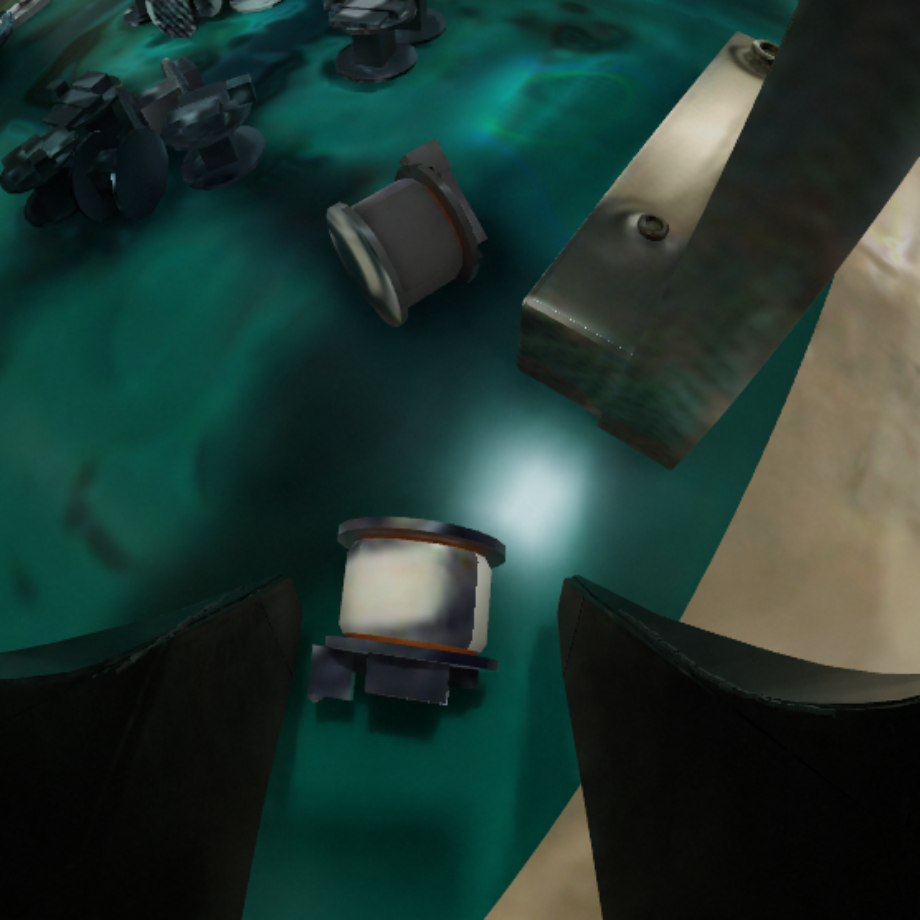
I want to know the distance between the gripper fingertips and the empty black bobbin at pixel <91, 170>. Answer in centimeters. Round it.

Approximately 16 centimetres

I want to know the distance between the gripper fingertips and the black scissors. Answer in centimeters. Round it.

Approximately 38 centimetres

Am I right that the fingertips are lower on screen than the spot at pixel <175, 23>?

Yes

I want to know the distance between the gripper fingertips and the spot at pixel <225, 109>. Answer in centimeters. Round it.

Approximately 15 centimetres

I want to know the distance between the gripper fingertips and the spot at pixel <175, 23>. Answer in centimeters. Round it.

Approximately 25 centimetres

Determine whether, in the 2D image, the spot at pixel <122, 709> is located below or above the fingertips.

Below

